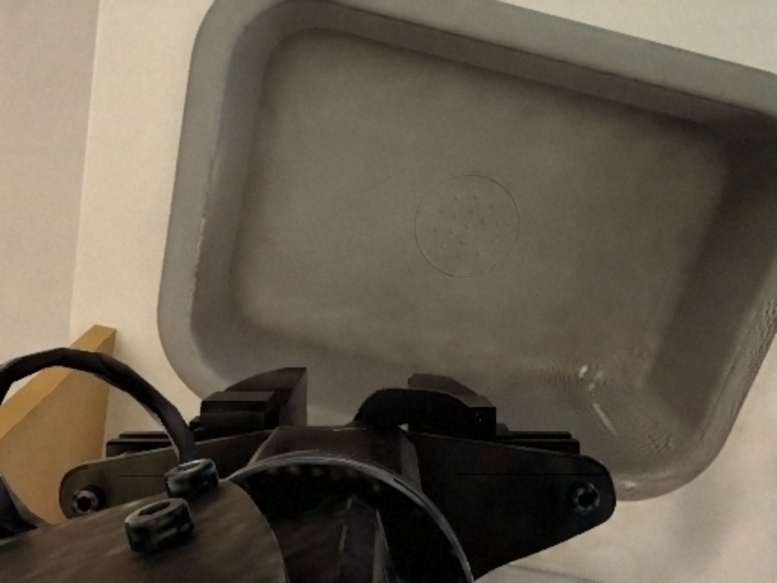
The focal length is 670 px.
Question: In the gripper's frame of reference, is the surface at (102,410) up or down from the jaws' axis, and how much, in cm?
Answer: 2.0 centimeters down.

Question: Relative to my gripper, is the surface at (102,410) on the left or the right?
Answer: Left.

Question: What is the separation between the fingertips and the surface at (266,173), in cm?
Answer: Roughly 15.8 centimeters.

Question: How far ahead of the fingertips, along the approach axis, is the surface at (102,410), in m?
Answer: Roughly 0.091 meters.

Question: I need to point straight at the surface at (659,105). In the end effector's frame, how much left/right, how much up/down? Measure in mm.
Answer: 121 millimeters to the right, 107 millimeters up.

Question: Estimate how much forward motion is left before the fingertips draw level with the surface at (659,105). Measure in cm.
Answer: Roughly 9.2 centimeters.

